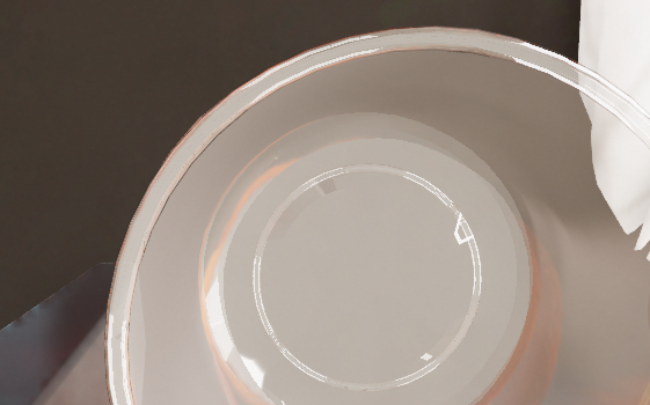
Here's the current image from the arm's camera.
Between point column 80, row 354 and point column 610, row 28, the one closer to the camera is point column 80, row 354.
Measured from the camera, the glass at column 392, row 344 is 13.8 cm away.
Depth-wise, point column 642, row 52 exceeds point column 77, row 362 by 6.9 cm.
The distance between the lens and point column 579, row 53 is 16.7 cm.
Looking through the camera, point column 52, row 300 is about 9.7 cm away.
Point column 620, row 16 lies at roughly 15.2 cm from the camera.
In the real scene, point column 80, row 354 and the glass at column 392, row 344 are separated by 6.0 cm, point to point.
